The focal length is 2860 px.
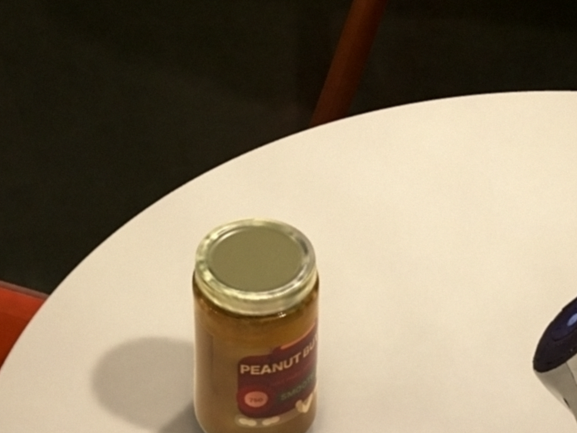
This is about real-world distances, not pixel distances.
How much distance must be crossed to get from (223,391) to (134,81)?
5.135 ft

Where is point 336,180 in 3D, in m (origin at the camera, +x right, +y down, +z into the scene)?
(0.038, -0.028, 2.260)

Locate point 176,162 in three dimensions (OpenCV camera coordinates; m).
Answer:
(-0.134, -0.064, 3.422)

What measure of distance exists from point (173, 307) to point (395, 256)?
177 mm

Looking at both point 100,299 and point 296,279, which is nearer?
point 296,279

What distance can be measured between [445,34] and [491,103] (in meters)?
1.285

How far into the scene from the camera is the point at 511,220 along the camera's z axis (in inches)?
87.65

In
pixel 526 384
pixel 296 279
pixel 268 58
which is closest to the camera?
pixel 296 279

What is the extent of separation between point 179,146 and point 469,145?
1.186 metres

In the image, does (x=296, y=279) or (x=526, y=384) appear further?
(x=526, y=384)

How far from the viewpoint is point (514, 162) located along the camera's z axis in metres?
2.276

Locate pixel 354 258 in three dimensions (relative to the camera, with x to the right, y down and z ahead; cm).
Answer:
(5.1, 3.2, 219.4)

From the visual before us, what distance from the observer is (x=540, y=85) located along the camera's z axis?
11.591 feet

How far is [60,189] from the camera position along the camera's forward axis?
11.107ft

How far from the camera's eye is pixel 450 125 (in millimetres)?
2309

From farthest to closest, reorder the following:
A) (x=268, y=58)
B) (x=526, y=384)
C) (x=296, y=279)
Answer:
1. (x=268, y=58)
2. (x=526, y=384)
3. (x=296, y=279)

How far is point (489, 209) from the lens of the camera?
223.5 cm

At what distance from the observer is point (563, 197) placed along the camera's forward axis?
2246 millimetres

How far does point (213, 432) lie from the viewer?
2.039 meters

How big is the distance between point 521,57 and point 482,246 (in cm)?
139.4

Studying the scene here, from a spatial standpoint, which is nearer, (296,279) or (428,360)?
(296,279)

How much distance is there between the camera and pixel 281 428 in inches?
79.74

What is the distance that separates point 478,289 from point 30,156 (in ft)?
4.414
